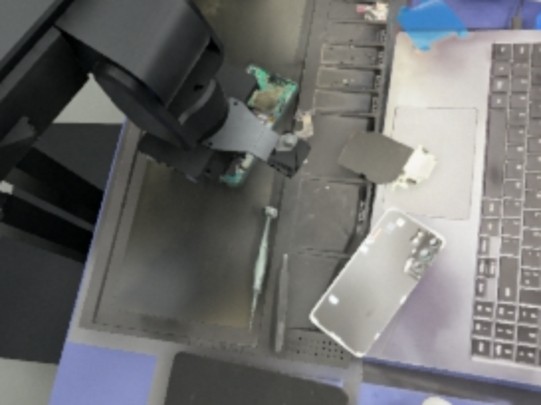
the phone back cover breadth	65 millimetres
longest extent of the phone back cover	143 millimetres
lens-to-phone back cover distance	439 millimetres
